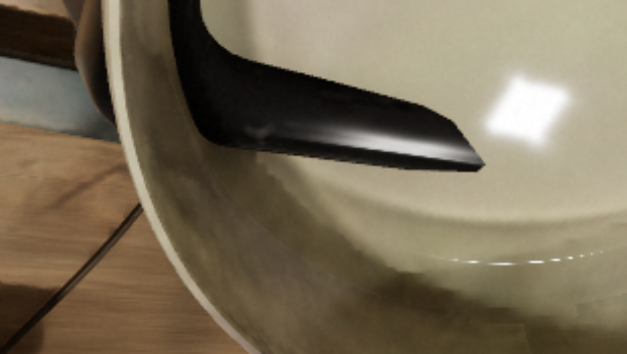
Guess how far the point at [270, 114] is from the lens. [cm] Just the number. 26.3
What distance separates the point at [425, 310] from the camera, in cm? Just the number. 31.6
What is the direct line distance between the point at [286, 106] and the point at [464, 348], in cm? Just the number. 10.4
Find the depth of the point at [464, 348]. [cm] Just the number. 31.7
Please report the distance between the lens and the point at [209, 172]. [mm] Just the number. 262
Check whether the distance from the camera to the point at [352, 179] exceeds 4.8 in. Yep
